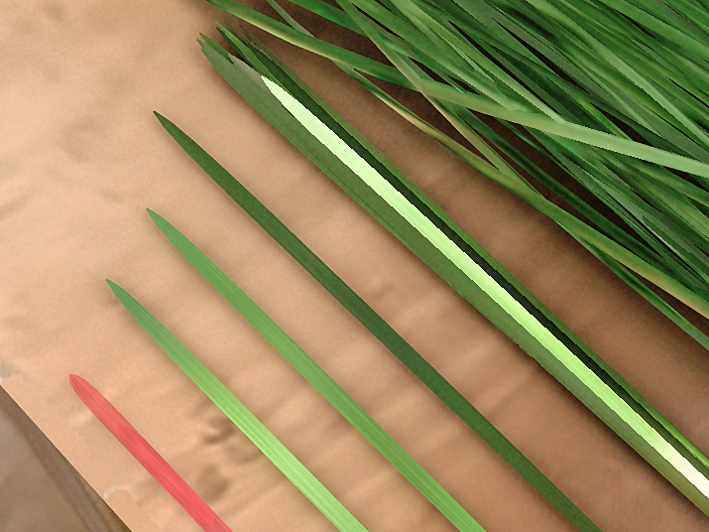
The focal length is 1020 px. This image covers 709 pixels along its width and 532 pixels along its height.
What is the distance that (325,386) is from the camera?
317 mm

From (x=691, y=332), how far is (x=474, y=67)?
10.9cm

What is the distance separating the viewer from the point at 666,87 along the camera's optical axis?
1.057 feet

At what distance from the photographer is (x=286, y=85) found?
344 mm

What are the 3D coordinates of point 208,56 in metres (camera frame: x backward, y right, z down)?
(-0.349, -0.050, -0.072)

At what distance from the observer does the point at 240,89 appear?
34.6cm

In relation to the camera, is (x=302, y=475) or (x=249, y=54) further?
(x=249, y=54)

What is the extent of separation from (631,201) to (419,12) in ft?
0.298

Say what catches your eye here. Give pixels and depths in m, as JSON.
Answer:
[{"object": "single green leaf", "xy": [354, 302], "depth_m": 0.325}]

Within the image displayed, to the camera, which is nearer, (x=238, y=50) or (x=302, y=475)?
(x=302, y=475)

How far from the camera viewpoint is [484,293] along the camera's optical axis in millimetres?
323

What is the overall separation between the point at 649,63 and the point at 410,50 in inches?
3.03

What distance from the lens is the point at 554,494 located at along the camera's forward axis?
30.9cm

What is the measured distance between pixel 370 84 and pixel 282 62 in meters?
0.033

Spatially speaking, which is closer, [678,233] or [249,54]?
[678,233]

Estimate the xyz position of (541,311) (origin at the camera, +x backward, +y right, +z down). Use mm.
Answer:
(-322, 60, 14)

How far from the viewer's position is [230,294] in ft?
1.066

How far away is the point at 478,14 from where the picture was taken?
0.339 meters
